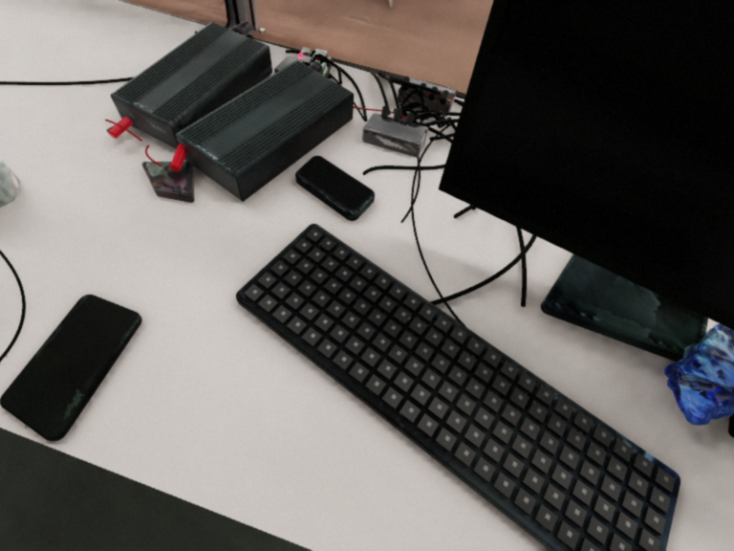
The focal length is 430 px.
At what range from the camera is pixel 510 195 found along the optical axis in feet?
1.442

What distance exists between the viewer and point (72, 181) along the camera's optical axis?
1.907 ft

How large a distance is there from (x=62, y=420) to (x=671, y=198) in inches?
23.01

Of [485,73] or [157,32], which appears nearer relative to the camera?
[485,73]

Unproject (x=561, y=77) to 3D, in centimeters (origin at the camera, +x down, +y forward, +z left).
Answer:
(-15.5, 33.1, -15.3)

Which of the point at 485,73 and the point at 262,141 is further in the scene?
the point at 262,141

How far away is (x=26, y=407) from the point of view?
1.363 ft

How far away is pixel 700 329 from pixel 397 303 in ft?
1.202

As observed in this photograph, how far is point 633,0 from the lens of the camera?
27.4 centimetres

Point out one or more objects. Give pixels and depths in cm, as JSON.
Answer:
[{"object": "phone", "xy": [49, 386], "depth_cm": 42.7}, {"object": "black keyboard", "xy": [532, 444], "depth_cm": 42.1}]

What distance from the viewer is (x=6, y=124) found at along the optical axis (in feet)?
2.065

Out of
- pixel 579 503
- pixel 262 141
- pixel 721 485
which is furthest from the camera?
pixel 262 141

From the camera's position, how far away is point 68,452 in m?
0.406

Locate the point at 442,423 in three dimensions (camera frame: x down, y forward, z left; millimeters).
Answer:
(148, 426, -76)

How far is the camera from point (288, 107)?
61.5cm

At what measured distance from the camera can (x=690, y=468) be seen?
432mm

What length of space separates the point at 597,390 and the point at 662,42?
0.347 meters

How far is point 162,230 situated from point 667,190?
0.548 meters
